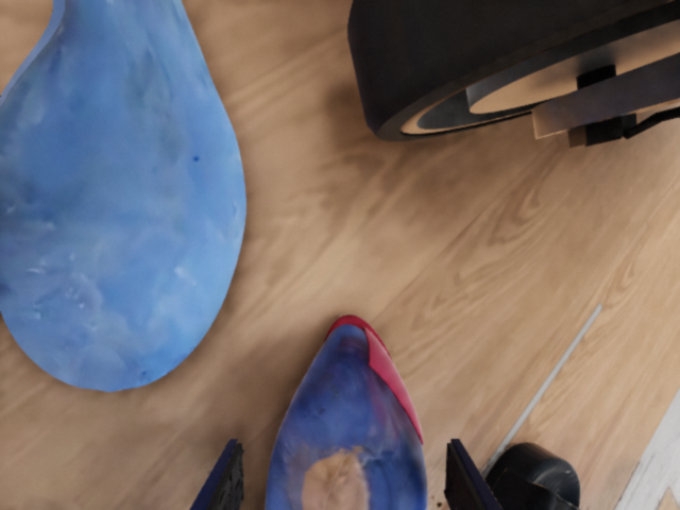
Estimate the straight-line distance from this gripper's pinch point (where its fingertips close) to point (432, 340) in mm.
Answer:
116

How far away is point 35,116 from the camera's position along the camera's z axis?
10.8 centimetres

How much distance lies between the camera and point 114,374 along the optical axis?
14.7cm

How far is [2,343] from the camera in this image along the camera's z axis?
0.442 ft

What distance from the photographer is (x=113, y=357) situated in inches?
5.69

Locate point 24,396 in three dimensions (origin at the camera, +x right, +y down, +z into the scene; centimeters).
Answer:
(-13.2, 5.9, 13.9)

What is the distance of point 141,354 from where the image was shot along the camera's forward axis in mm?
148

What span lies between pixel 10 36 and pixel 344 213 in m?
0.162

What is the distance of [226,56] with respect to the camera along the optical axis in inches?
6.55

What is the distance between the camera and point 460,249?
24.2 centimetres

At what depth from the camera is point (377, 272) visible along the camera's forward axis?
8.34 inches

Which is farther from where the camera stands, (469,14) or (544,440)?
(544,440)

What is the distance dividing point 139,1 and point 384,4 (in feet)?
0.363

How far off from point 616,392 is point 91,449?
454mm

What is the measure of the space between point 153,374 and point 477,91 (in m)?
0.182

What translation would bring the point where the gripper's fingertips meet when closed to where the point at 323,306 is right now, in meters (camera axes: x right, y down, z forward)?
(-0.012, -0.062, 0.053)

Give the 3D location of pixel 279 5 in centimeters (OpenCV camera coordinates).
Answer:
(-3.2, -13.3, 17.7)

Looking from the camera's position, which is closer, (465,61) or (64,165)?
(465,61)

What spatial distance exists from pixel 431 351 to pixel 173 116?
0.208 meters

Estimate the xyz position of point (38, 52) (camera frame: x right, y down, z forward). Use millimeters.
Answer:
(-95, -64, 105)

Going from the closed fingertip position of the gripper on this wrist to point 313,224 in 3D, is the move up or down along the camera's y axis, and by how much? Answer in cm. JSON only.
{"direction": "up", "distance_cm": 11.0}

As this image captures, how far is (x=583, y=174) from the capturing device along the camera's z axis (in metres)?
0.305

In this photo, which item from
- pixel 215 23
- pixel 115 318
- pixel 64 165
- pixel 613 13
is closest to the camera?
pixel 613 13

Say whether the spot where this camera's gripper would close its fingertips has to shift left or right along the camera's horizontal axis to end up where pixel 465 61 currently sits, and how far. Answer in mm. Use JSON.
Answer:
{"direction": "right", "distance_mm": 28}

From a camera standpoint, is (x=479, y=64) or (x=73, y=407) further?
(x=73, y=407)

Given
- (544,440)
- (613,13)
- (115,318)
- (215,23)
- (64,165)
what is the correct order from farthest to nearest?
(544,440) → (215,23) → (115,318) → (64,165) → (613,13)

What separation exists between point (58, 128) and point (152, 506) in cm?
17.3
